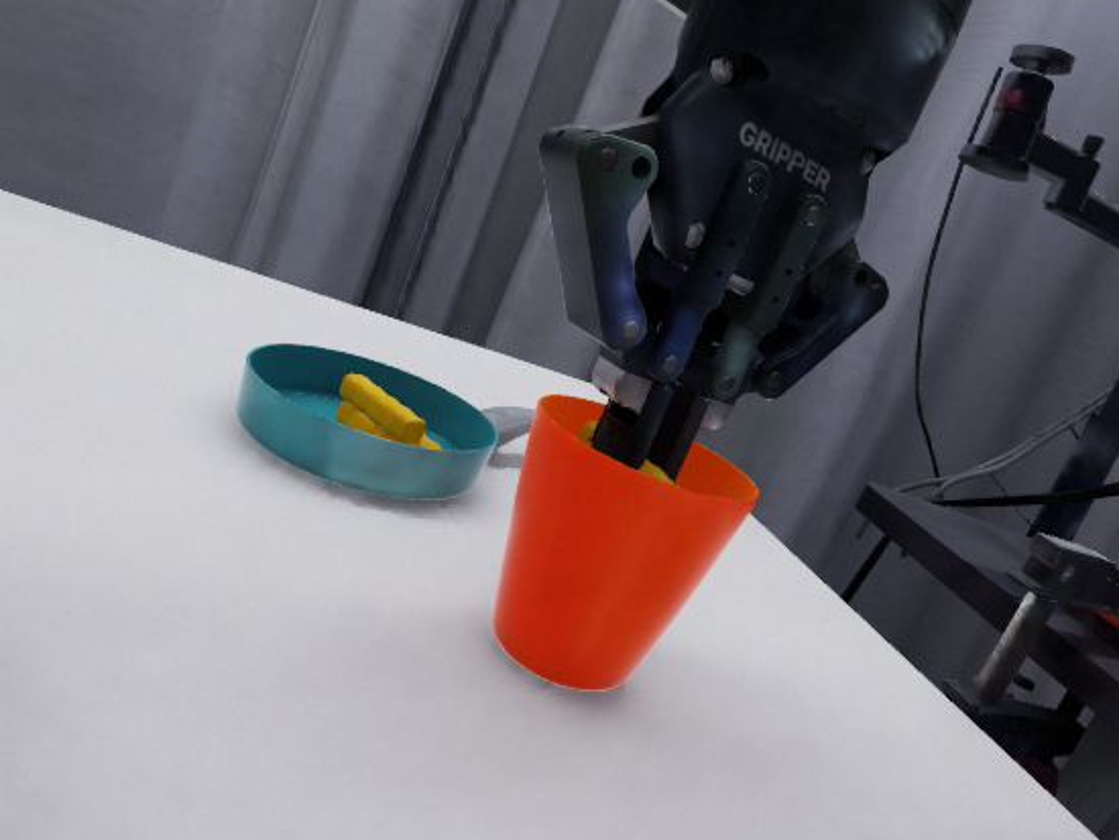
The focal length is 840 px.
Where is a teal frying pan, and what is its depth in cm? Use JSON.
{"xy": [289, 395], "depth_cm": 40.8}
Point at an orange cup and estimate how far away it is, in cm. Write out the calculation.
Location: (591, 613)
Opposite edges: (510, 514), (693, 592)
Span in pixels = sqrt((693 - 510)^2 + (592 - 514)^2) = 199 px
Actual span: about 6.3 cm
Distance = focal length * actual span / span in pixels = 840 * 6.3 / 199 = 26.6 cm
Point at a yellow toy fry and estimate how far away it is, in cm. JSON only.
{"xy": [352, 393], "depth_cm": 39.0}
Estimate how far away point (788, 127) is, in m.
0.241
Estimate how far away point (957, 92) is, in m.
1.392
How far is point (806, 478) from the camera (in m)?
1.581
